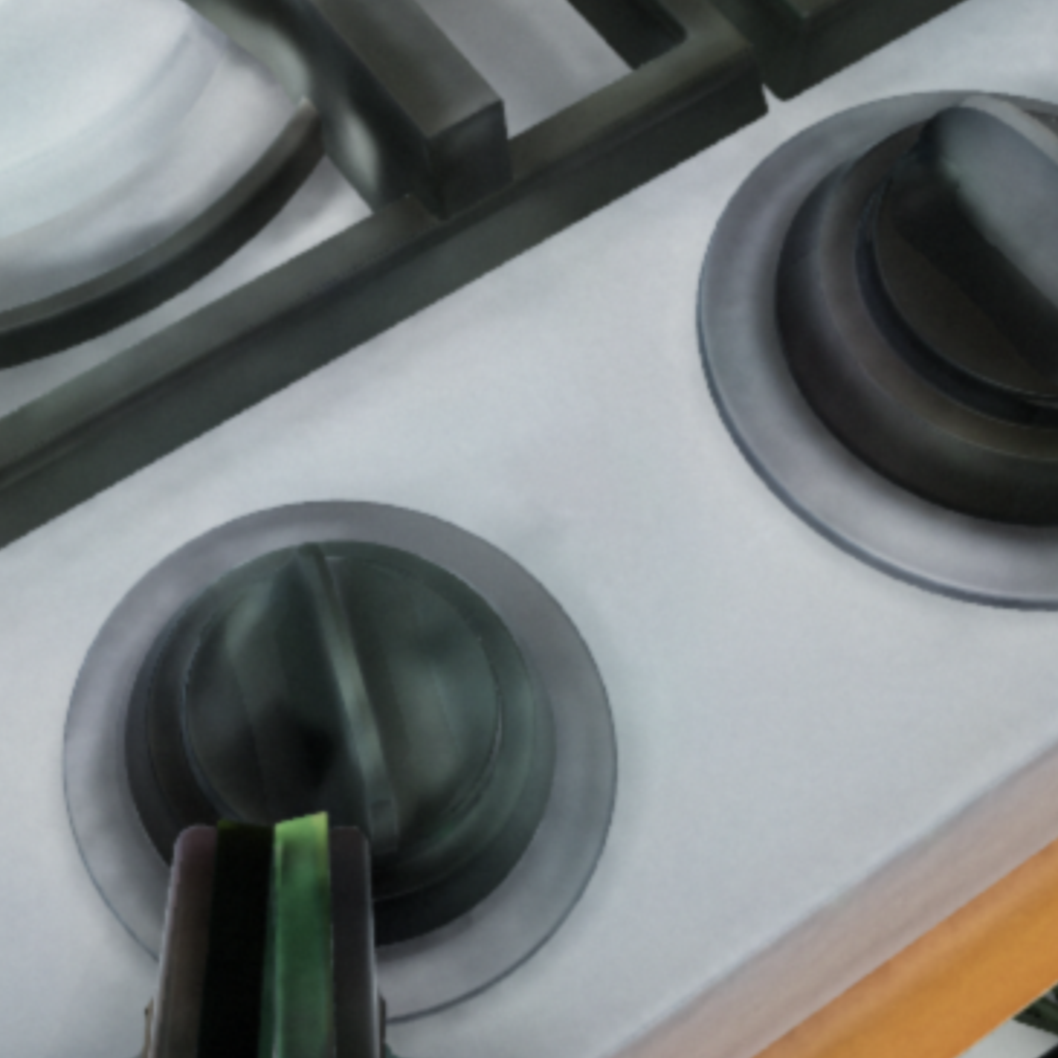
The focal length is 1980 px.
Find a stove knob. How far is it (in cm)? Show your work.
Pixel: (1015, 346)
Endpoints: (1001, 102), (1001, 524)
Span in pixels = 524 - 102 = 422 px
True span ~ 3.9 cm
Depth = focal length * true span / span in pixels = 1980 * 3.9 / 422 = 18.3 cm
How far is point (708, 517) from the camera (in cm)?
19.2
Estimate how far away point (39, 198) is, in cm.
20.7
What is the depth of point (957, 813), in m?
0.179
